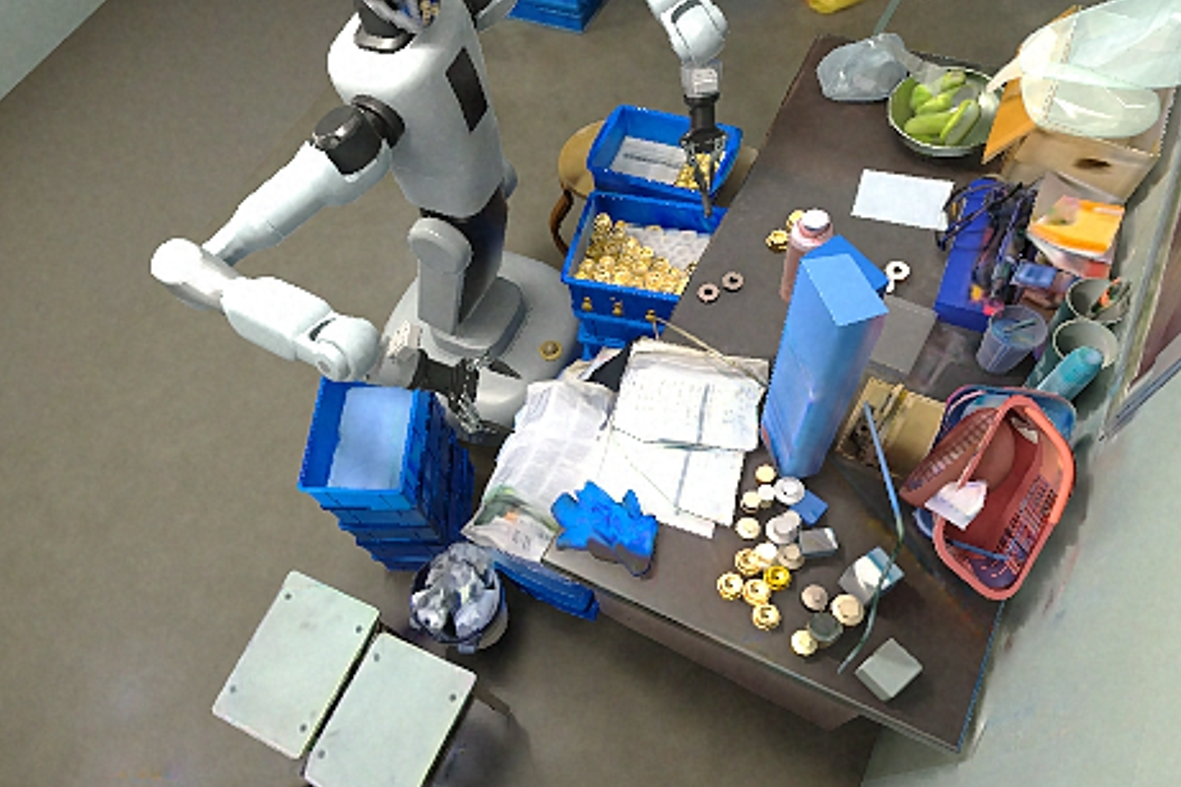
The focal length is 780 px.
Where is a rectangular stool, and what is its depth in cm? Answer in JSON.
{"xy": [354, 762], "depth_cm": 158.7}
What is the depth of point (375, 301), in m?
2.643
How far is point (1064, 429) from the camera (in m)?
1.139
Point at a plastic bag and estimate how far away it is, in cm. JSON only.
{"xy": [1118, 70], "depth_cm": 129.8}
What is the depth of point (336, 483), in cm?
181.2
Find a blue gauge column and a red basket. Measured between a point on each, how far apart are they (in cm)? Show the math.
Blue gauge column: pixel (805, 378), depth ~ 107.4 cm
Red basket: pixel (959, 485), depth ~ 109.1 cm
Offset across the image ~ 26.7 cm
Depth offset = 109.1 - 107.4 = 1.7 cm
Straight-line distance = sqrt(offset across the image**2 + depth offset**2) = sqrt(26.7**2 + 1.7**2) = 26.8 cm
